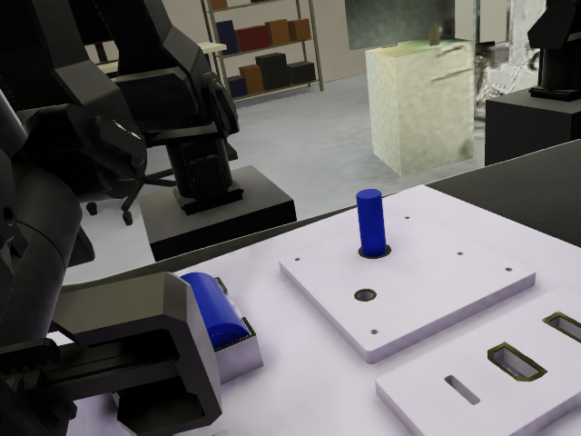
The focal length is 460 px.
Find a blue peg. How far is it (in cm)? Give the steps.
Pixel: (365, 212)
Edge pixels: (368, 188), (374, 257)
Size in pixels = sqrt((374 - 368)**2 + (257 - 188)**2) = 69 px
Physical size ~ 4.4 cm
Depth = focal length * physical size / size in pixels = 460 * 4.4 / 69 = 29.3 cm
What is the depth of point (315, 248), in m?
0.316
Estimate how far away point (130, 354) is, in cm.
15.5
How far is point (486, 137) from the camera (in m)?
0.688
